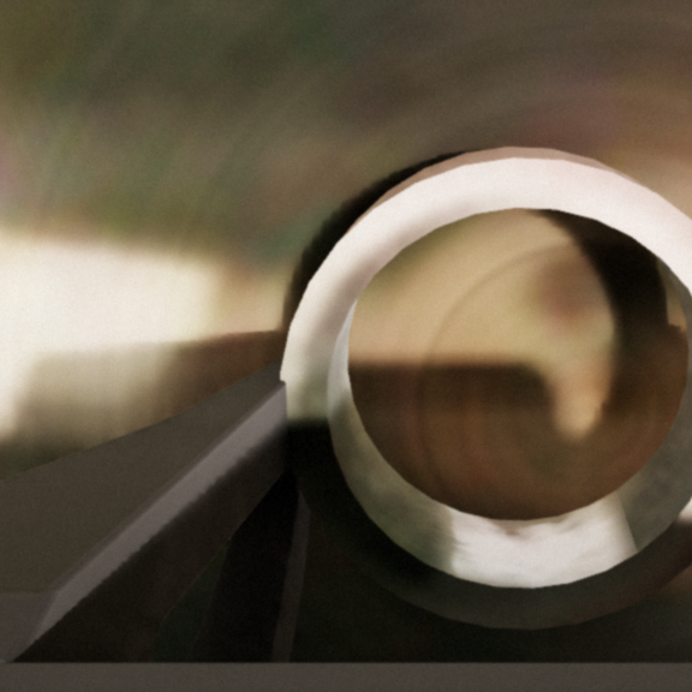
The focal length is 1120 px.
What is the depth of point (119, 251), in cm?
15.0
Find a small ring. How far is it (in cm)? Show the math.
Pixel: (626, 544)
Edges: (386, 589), (663, 198)
Apparent span = √((663 − 386)² + (589 − 198)²) = 479 px
Physical span ≈ 5.2 cm
Depth = focal length × physical span ÷ apparent span = 1120 × 5.2 ÷ 479 = 12.2 cm
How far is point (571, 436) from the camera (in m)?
0.166
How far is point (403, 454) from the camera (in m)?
0.165
